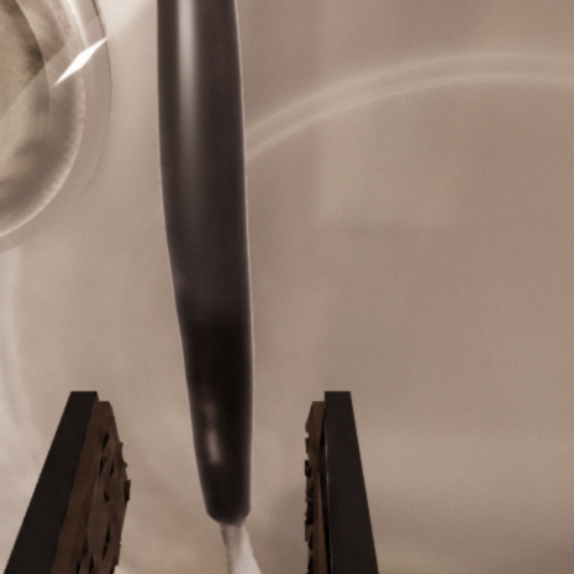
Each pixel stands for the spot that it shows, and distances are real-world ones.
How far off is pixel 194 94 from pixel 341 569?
0.069 metres

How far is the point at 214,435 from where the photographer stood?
14.6 centimetres

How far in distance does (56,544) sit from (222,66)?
70 millimetres

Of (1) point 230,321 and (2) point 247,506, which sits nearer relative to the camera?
(1) point 230,321

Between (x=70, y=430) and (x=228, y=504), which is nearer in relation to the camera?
(x=70, y=430)

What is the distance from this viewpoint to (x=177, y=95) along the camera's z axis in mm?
111

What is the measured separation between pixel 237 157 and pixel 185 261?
2.0 cm

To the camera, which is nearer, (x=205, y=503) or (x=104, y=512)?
(x=104, y=512)

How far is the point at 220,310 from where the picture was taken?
0.131 metres

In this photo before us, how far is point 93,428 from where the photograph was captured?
116 millimetres

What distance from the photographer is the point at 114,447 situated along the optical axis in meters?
0.123

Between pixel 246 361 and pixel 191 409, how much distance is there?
0.016 metres

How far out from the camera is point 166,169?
119 millimetres

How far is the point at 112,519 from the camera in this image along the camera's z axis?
121 mm

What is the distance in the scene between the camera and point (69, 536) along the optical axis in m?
0.102

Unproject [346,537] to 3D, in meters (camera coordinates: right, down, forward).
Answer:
(0.008, 0.033, 0.101)

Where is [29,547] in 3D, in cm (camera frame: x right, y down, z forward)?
(-3.4, 3.4, 10.0)
